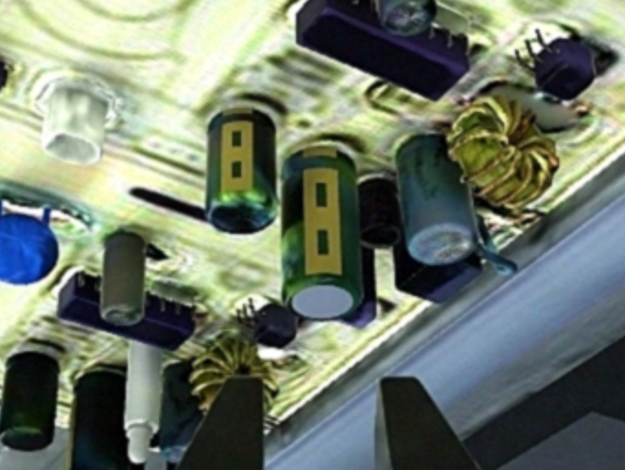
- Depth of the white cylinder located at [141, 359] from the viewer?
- Approx. 199 mm.
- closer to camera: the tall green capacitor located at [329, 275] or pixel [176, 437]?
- The tall green capacitor located at [329, 275].
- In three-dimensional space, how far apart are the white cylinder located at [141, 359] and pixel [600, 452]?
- Approx. 202 mm.
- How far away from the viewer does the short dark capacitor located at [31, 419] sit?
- Approx. 199 mm.
